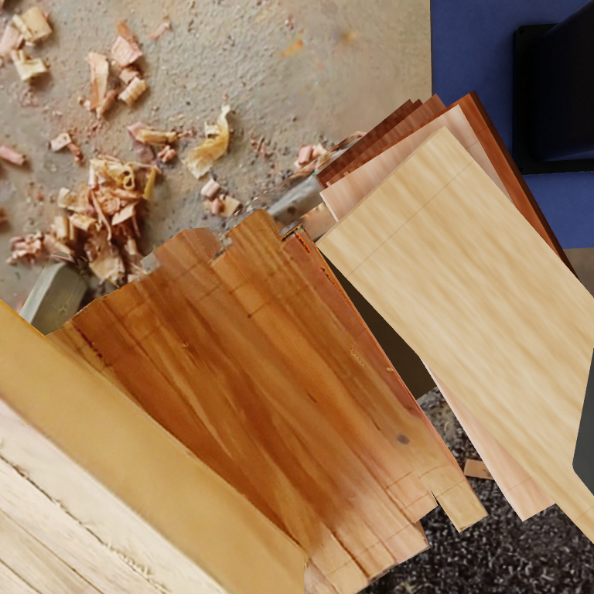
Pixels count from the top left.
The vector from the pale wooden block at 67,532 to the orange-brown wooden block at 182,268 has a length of 0.14 m.
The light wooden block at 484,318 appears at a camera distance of 0.24 m.
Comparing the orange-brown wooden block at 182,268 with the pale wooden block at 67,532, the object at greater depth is the orange-brown wooden block.
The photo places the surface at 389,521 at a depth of 0.33 m.
